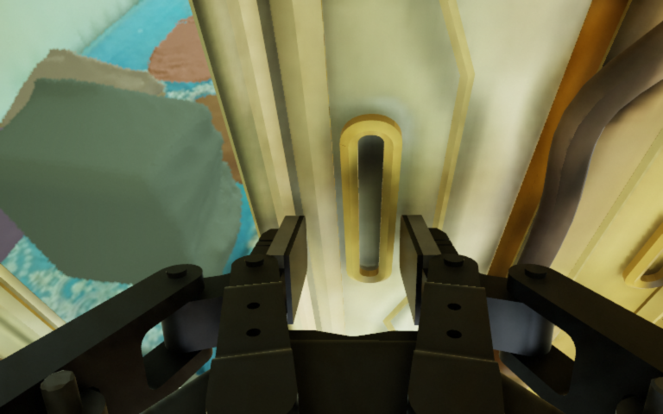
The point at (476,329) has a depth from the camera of 7.5 cm.
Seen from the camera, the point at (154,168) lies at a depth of 13.1 cm.
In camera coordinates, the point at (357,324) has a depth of 22.4 cm.
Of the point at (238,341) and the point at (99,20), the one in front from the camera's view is the point at (238,341).
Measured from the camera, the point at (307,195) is 14.8 cm away.
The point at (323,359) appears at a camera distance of 7.7 cm.
